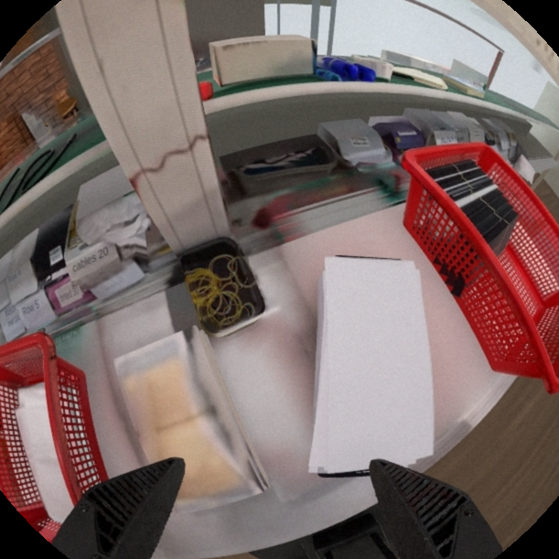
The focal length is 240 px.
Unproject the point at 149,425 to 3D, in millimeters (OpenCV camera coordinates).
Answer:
(-111, 126, 162)

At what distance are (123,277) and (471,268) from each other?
15.60 inches

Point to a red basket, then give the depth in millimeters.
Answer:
(484, 337), 224 millimeters

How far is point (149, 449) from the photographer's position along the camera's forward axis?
15.2cm

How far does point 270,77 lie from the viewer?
17.5 cm

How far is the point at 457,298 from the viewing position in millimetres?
241

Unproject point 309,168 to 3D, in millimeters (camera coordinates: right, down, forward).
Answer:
(46, -168, 341)

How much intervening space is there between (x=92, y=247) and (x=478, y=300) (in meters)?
0.443

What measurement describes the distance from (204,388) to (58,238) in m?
0.297

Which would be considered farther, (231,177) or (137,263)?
(231,177)

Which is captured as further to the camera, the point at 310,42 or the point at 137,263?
the point at 137,263

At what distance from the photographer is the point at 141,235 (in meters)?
0.284

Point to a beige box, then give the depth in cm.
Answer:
(249, 60), 15.5 cm

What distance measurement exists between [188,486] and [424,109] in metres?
0.695

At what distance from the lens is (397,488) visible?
0.214 feet

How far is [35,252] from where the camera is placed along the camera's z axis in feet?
0.763

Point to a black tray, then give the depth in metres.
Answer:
(208, 250), 0.246 metres

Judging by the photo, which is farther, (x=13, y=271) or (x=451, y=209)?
(x=13, y=271)

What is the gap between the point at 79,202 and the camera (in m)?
0.234

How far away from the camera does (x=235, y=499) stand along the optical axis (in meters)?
0.137
